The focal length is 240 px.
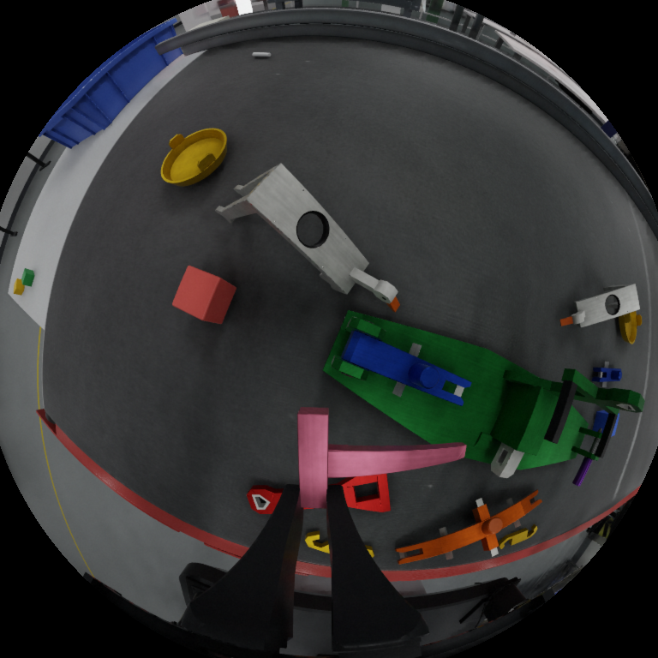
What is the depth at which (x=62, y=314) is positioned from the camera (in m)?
0.21

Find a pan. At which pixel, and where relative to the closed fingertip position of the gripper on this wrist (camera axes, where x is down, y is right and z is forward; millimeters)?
(212, 149), offset (-285, -129, 111)

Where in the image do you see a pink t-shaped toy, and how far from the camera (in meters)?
(311,442), 0.086 meters

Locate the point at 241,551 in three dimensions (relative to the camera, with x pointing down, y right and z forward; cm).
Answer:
(26.9, -10.6, 18.8)

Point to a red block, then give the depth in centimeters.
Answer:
(212,298), 16.7 centimeters

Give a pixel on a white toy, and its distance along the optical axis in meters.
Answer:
(338, 260), 0.170 meters

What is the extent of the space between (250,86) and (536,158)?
474mm

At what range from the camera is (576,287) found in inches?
7.90

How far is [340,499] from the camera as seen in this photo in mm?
78

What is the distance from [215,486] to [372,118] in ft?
1.52

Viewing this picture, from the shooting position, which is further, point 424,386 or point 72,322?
point 72,322

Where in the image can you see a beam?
(487, 531)

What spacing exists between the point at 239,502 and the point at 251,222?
0.933 feet

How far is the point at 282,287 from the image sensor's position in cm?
20.6

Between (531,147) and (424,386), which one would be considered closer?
(424,386)

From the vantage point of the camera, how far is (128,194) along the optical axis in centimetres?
21.7

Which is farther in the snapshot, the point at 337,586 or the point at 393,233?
the point at 393,233

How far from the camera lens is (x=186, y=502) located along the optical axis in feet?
0.63

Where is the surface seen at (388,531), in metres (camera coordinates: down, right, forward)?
(0.215, 0.063, 0.186)

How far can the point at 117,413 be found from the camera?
198mm

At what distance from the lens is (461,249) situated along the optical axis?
20.6 cm

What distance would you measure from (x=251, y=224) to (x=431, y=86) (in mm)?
383
